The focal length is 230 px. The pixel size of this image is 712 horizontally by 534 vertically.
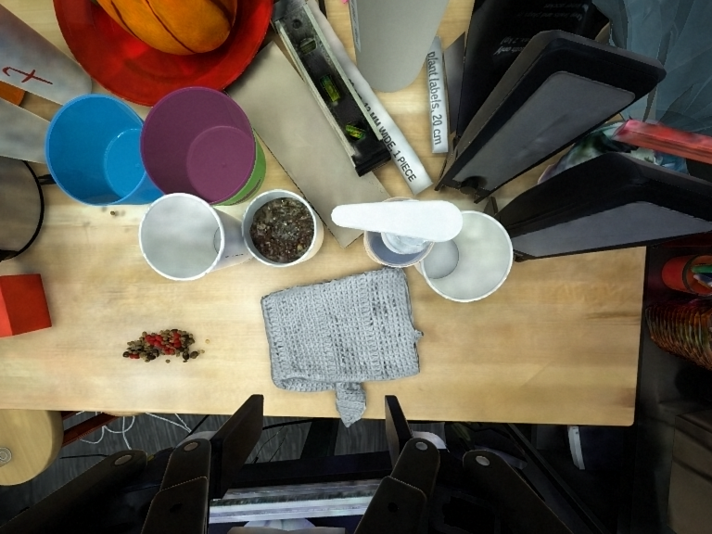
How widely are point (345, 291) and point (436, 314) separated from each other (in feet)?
0.39

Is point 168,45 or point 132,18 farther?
point 168,45

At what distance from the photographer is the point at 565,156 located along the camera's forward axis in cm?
21.9

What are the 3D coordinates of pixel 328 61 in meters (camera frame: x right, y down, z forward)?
(-0.032, -0.237, 0.260)

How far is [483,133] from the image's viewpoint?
168mm

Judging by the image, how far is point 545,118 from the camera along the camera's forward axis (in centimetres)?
14.0

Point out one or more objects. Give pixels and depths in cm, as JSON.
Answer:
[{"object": "white paper cup", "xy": [173, 237], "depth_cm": 23.4}, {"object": "spirit level", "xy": [336, 86], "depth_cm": 26.2}, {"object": "black framed panel", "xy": [542, 225], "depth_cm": 17.7}]

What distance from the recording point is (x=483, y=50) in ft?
0.82

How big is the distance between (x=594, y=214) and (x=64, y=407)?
0.63 metres

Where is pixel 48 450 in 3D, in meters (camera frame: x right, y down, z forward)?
(-0.927, 0.552, 0.681)

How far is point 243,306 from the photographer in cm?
29.9

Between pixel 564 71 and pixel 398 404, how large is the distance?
187 mm

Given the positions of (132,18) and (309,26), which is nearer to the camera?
(132,18)

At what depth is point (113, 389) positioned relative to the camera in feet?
1.03

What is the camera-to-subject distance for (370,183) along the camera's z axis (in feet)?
0.88

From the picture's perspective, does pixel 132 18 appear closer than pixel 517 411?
Yes

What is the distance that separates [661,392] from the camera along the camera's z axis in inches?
19.98

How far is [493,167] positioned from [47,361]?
0.61m
